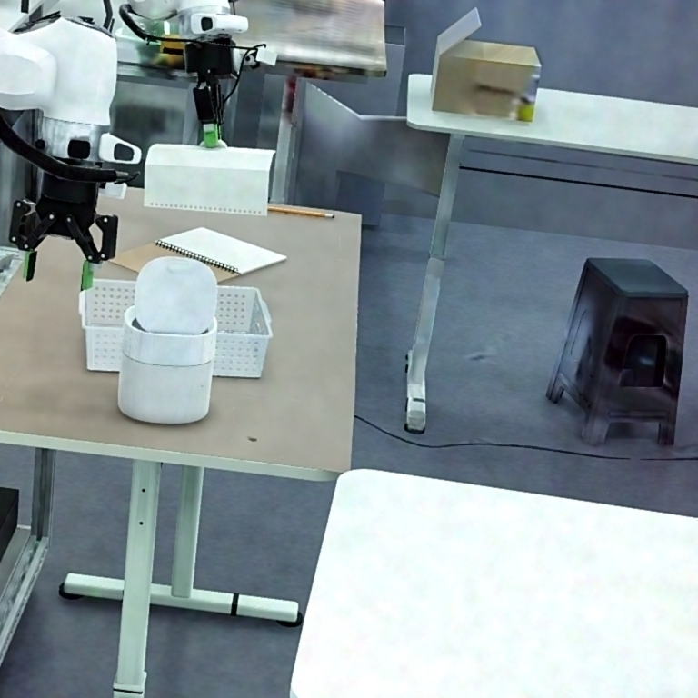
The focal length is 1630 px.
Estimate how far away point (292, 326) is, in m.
2.735
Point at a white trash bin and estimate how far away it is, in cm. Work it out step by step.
Location: (156, 365)
Opposite edges: (162, 423), (175, 257)
Apparent size = sqrt((175 - 162)^2 + (423 - 257)^2) = 167 px
Actual size: about 24.1 cm
Depth = focal length * actual size / apparent size = 1630 * 24.1 / 167 = 235.2 cm
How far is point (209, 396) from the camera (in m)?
2.374
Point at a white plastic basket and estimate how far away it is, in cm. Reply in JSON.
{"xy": [244, 346], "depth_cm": 248.8}
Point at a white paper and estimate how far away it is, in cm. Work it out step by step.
Location: (234, 173)
Opposite edges: (145, 170), (269, 180)
Apparent size = sqrt((269 - 145)^2 + (180 - 170)^2) = 124 px
Actual size: about 20.9 cm
Depth = focal length * actual size / apparent size = 1630 * 20.9 / 124 = 274.7 cm
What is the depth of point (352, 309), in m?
2.837
